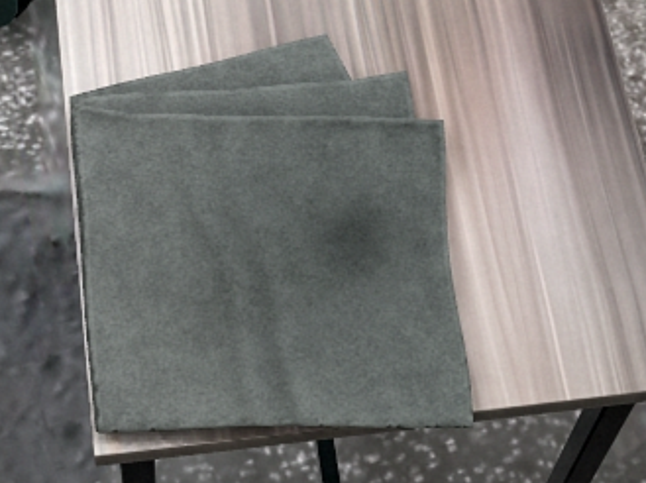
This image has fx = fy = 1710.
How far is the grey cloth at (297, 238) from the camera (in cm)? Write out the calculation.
Physical size: about 19.0 cm
Edge pixels: (80, 257), (447, 226)
Size in pixels = sqrt((447 - 80)^2 + (257 - 226)^2) = 368 px
Distance = focal length * physical size / size in pixels = 1710 * 19.0 / 368 = 88.3 cm
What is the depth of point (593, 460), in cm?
101.2
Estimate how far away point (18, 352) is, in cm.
132.5
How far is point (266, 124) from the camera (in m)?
0.908
